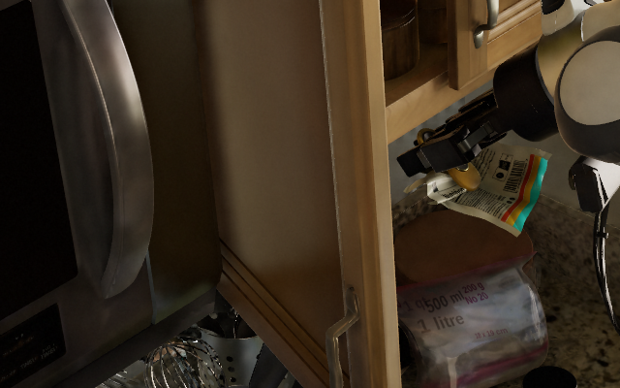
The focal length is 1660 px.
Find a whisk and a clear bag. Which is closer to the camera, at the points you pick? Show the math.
Whisk: pixel (152, 371), depth ~ 173.3 cm
Clear bag: pixel (477, 341), depth ~ 199.4 cm
Depths: 173.3 < 199.4
Answer: whisk
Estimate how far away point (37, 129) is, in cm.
113.6
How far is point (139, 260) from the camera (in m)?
1.229
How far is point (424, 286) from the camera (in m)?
2.032
